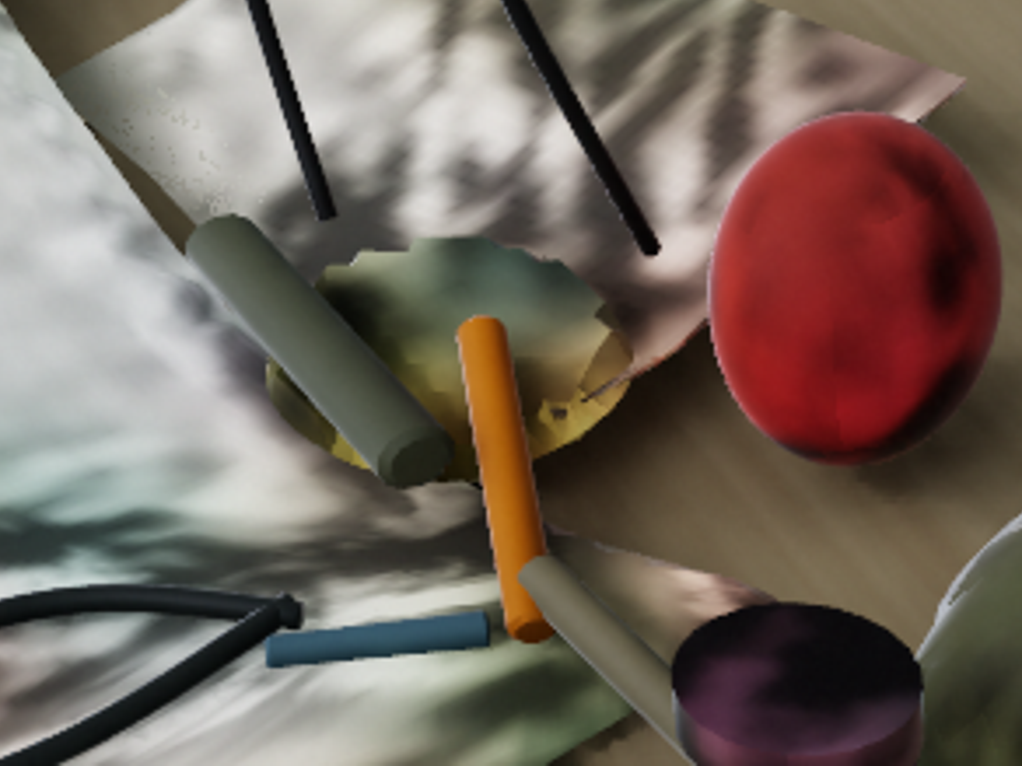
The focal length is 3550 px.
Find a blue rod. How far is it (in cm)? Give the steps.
Pixel: (421, 638)
Endpoints: (266, 651), (489, 628)
Size in pixels = √((489 − 266)² + (651 − 628)²) = 224 px
True size ≈ 3.7 cm
Distance = focal length × true size / size in pixels = 3550 × 3.7 / 224 = 58.6 cm
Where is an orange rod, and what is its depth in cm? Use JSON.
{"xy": [526, 522], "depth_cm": 60.4}
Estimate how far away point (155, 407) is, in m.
0.652
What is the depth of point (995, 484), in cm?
63.8
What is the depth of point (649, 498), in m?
0.637
